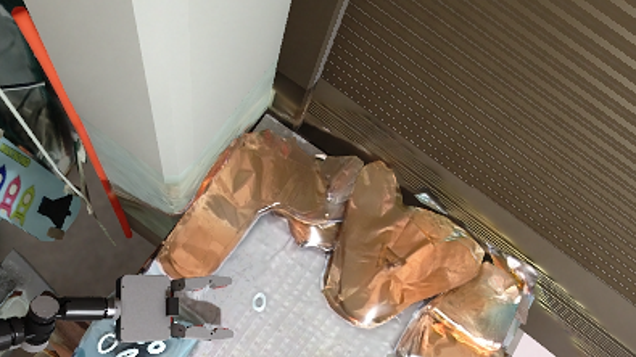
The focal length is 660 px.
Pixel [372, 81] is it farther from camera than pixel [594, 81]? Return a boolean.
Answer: True
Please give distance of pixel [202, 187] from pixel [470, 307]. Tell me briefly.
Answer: Just about 76 cm.
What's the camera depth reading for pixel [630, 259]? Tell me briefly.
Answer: 142 cm from the camera.
